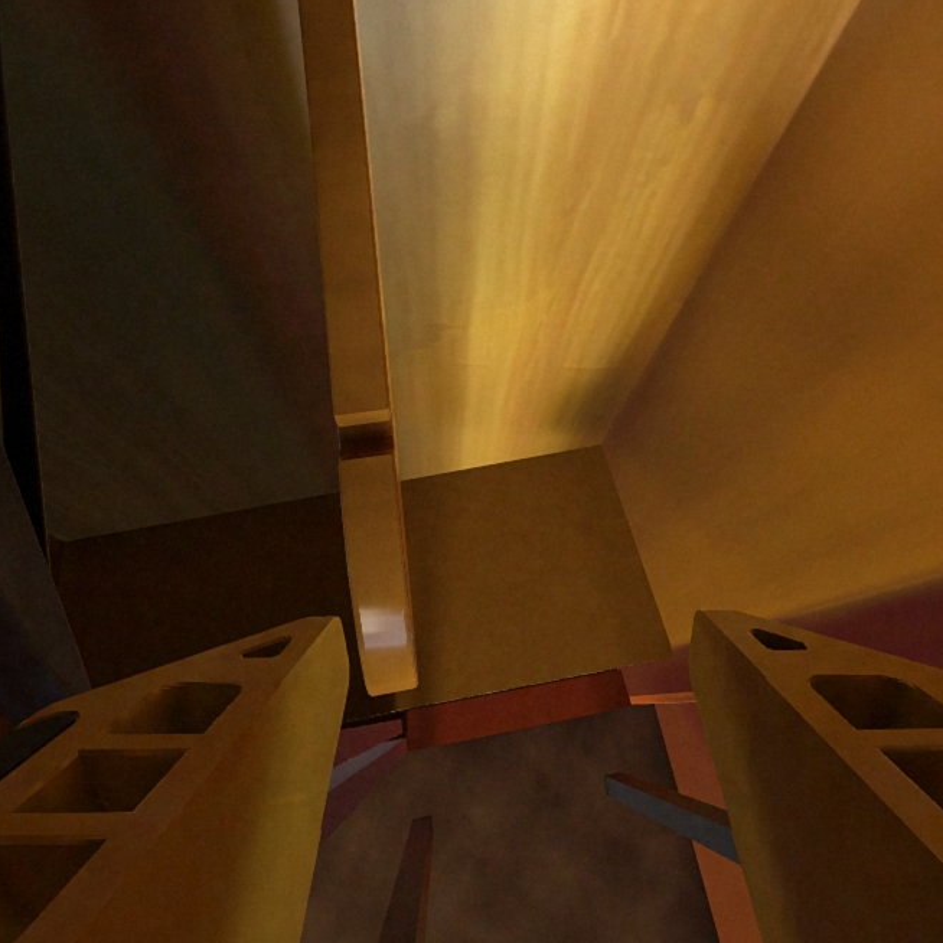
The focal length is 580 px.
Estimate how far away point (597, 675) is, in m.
1.50
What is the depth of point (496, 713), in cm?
144.4
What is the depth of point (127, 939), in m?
0.04
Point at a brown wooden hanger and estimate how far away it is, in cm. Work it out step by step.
Pixel: (377, 470)
Opposite edges: (321, 278), (380, 272)
Apparent span = √((380 − 321)² + (278 − 272)²) = 59 px
Physical span ≈ 1.5 cm
Depth = focal length × physical span ÷ apparent span = 580 × 1.5 ÷ 59 = 14.7 cm
